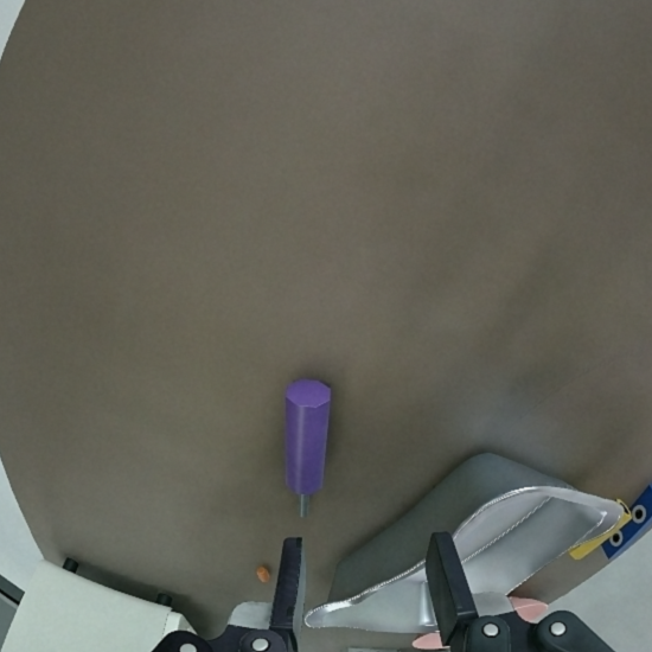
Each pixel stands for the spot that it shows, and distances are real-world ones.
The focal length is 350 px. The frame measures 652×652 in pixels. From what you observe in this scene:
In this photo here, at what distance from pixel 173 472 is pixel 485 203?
0.236m

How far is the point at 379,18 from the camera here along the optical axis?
0.096 meters

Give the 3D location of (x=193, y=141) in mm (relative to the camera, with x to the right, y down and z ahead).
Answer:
(-54, -73, 120)

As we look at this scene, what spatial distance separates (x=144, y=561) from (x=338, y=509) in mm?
255

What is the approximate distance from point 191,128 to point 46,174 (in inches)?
3.30

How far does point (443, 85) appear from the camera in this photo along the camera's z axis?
0.108m

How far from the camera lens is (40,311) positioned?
15.5 cm

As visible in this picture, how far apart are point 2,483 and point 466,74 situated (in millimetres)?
541

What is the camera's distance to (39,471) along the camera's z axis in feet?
0.745

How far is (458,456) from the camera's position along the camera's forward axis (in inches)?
7.52

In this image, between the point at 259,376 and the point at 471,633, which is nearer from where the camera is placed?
the point at 471,633

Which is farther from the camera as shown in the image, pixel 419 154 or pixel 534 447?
pixel 534 447

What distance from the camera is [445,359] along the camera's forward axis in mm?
161

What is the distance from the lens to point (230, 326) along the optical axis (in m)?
0.156

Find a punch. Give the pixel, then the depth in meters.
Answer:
(304,467), 0.166 meters

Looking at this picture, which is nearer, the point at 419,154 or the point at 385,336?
the point at 419,154

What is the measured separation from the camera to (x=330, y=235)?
0.136 meters

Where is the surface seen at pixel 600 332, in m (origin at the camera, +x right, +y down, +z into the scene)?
(0.151, 0.006, 0.153)
